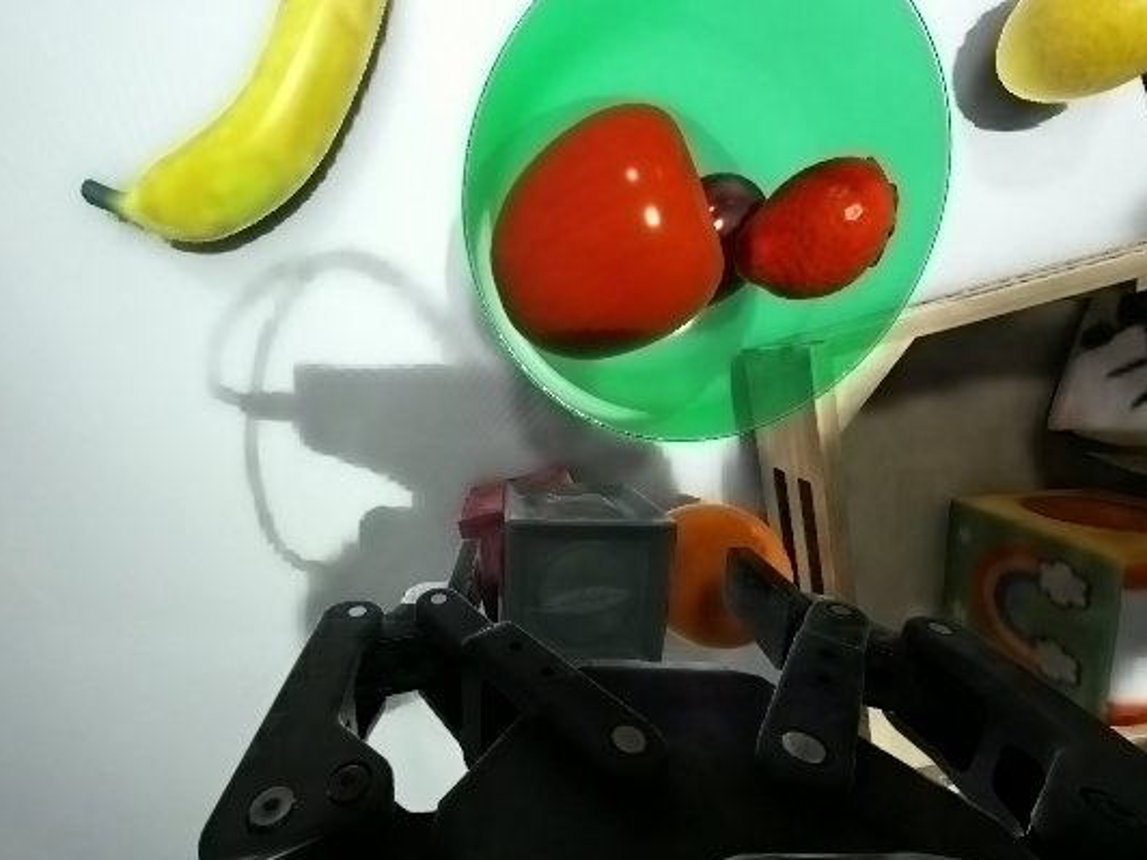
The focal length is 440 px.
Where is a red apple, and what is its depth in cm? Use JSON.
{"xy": [647, 240], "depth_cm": 12.0}
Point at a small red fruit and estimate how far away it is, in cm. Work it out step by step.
Pixel: (809, 227)
Edges: (781, 183), (854, 280)
Apparent size = √((854 - 781)² + (280 - 183)²) = 121 px
Physical size ≈ 4.1 cm
Depth = focal length · physical size / apparent size = 440 · 4.1 / 121 = 14.9 cm
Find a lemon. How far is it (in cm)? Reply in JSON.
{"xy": [1143, 20], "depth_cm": 15.6}
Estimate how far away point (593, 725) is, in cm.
6.8
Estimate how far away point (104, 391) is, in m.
0.235
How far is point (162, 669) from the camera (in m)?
0.275
